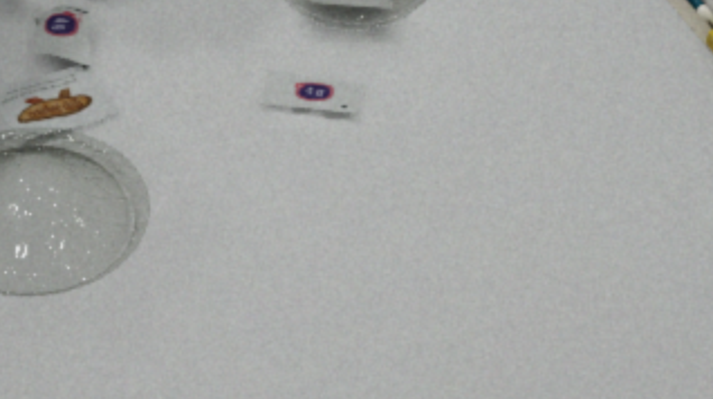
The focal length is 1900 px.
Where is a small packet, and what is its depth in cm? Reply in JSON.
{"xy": [310, 93], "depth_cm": 115.0}
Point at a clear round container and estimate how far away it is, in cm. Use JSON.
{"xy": [93, 214], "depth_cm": 102.6}
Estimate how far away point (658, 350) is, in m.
1.037
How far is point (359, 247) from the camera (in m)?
1.065
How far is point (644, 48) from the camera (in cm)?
122.5
